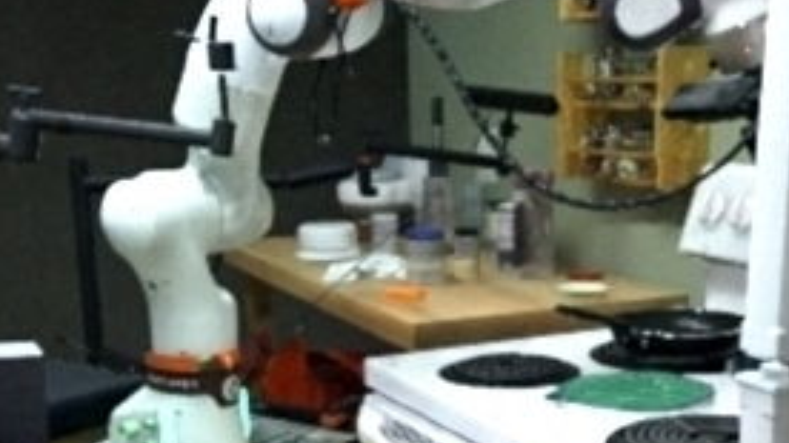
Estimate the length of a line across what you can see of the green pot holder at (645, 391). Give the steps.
Actual size ≈ 19.6 cm
Edges: (555, 391), (714, 391)
Apparent size = 714 − 555 = 159 px
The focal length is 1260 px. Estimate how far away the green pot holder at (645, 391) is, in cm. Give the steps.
Distance = focal length × actual size ÷ apparent size = 1260 × 19.6 ÷ 159 = 155.3 cm
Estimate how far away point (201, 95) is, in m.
1.505
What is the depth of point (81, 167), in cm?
210.5
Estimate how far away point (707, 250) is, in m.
1.910
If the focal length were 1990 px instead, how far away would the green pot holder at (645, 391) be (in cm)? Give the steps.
Distance = focal length × actual size ÷ apparent size = 1990 × 19.6 ÷ 159 = 245.3 cm
